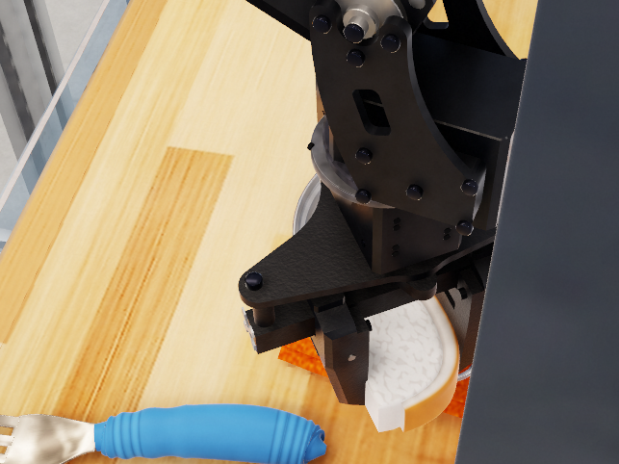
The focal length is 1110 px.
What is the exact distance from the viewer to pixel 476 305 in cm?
34.6

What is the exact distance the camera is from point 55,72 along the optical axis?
822mm

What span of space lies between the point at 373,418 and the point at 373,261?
74 mm

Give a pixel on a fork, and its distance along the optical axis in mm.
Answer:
[35,442], 434 mm

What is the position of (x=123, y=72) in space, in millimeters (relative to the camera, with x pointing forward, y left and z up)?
(563, 93, 80)

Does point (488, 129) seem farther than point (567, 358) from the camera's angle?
Yes

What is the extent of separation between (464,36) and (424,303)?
0.385 feet

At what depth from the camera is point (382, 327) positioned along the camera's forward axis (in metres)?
0.370

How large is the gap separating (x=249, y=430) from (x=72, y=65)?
21.6 centimetres

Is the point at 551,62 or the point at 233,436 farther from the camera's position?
the point at 233,436

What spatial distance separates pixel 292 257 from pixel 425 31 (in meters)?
0.079

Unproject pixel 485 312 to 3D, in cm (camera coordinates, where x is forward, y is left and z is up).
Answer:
(18.3, -2.9, -1.3)

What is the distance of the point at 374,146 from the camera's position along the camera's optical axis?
26.8 centimetres

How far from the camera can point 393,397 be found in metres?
0.354

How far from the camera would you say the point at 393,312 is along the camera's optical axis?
37.4 centimetres

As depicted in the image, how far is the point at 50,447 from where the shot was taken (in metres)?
0.430

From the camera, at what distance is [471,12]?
27.9 cm

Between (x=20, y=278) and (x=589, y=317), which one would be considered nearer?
(x=589, y=317)
